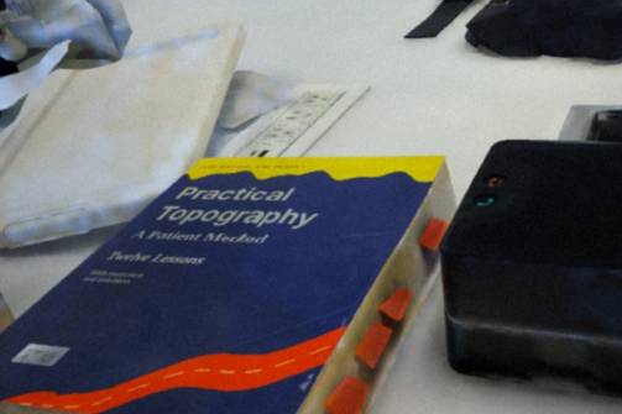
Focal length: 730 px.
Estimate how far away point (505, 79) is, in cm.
67.7
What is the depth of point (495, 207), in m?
0.348
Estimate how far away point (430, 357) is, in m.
0.372
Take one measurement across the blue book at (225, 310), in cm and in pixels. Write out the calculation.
True size ~ 19.2 cm
Opposite edges: (65, 276), (401, 348)
Size in pixels = sqrt((401 - 65)**2 + (348 - 276)**2) = 344 px
